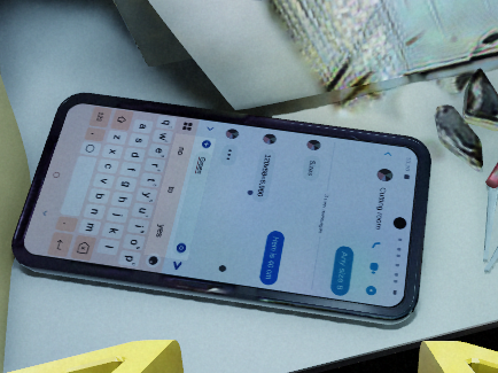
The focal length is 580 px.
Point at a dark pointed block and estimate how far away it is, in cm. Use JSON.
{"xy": [459, 144], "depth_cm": 25.0}
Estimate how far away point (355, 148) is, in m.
0.24
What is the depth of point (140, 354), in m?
0.07
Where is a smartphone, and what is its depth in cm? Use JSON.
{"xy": [352, 207], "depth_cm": 23.6}
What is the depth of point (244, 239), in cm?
23.1
